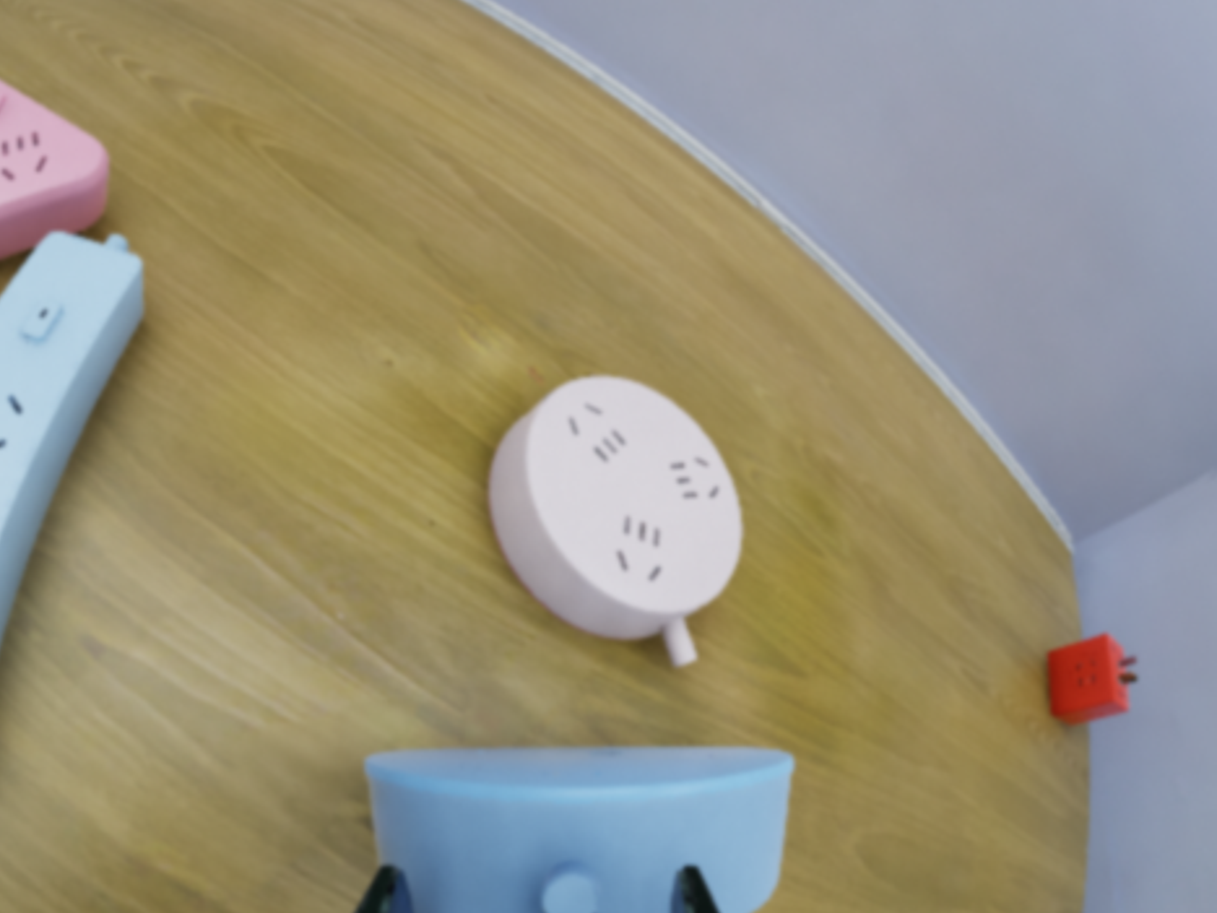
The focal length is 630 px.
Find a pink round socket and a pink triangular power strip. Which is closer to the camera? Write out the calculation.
Pink round socket: pixel (596, 508), depth ≈ 21.8 cm
Pink triangular power strip: pixel (1, 185), depth ≈ 14.1 cm
Depths: 14.1 < 21.8
Answer: pink triangular power strip
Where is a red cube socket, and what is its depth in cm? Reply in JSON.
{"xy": [1101, 688], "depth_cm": 36.6}
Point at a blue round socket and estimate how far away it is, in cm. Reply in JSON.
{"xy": [625, 846], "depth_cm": 9.6}
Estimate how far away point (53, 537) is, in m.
0.146
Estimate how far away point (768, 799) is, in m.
0.112
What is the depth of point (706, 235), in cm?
41.5
